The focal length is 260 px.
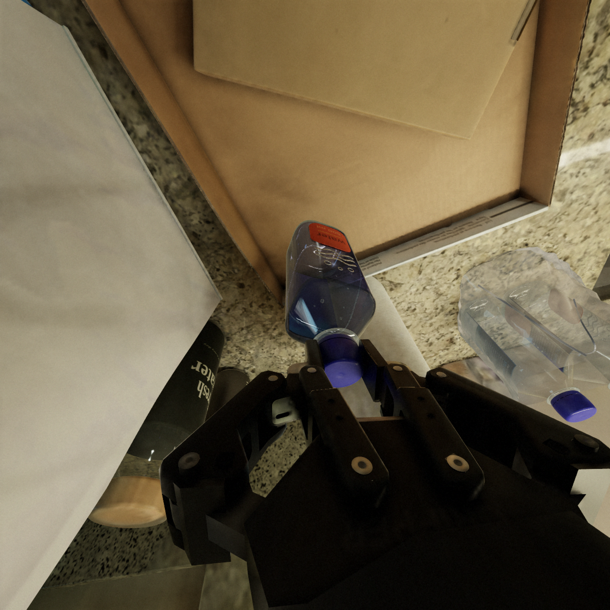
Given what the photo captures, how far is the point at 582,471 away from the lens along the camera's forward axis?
2.74 inches

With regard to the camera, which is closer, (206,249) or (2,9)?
(2,9)

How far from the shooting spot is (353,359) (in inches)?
5.84

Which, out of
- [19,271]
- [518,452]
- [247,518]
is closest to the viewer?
[247,518]

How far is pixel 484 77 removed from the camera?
0.625 feet

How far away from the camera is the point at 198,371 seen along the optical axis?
1.023 ft

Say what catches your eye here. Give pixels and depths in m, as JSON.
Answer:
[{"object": "bottle", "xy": [327, 305], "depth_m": 0.171}]

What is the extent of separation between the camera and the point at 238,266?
0.335 m

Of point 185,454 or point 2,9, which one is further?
point 2,9

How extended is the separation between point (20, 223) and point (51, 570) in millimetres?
143

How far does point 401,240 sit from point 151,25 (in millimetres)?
307

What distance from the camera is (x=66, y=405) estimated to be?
11.4 centimetres

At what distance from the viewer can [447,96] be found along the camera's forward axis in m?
0.198

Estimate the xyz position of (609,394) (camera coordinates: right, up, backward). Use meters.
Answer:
(0.461, -0.136, -0.387)

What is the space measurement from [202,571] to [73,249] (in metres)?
0.547

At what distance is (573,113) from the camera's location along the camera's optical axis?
257 mm

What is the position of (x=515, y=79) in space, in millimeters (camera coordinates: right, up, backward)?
(194, 208, -236)

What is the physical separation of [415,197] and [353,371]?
9.33 inches
